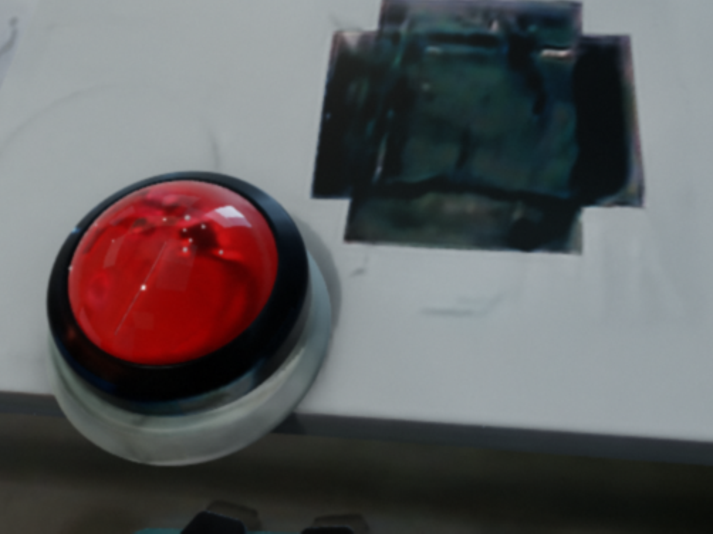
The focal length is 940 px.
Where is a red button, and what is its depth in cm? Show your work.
Pixel: (233, 313)
Endpoints: (188, 170), (188, 464)
Size in pixels = 464 - 170 = 294 px
Actual size: about 11.6 cm
Depth = focal length * actual size / size in pixels = 940 * 11.6 / 294 = 37.1 cm
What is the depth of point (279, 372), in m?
0.362
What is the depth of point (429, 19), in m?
0.489
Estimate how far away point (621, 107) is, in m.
0.452
